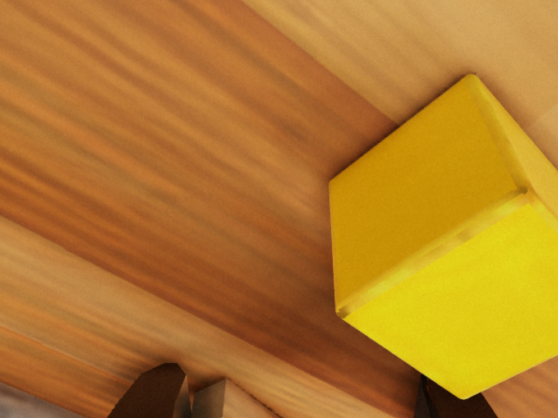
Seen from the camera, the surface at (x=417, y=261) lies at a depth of 68 mm.
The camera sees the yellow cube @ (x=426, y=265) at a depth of 68 mm.
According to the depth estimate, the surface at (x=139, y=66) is 86 mm from the camera.
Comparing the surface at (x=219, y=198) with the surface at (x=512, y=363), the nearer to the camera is the surface at (x=512, y=363).
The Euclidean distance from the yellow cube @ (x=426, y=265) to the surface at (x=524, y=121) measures 37 mm.
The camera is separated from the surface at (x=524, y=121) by 90 mm.
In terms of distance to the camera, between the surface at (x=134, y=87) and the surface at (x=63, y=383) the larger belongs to the surface at (x=63, y=383).
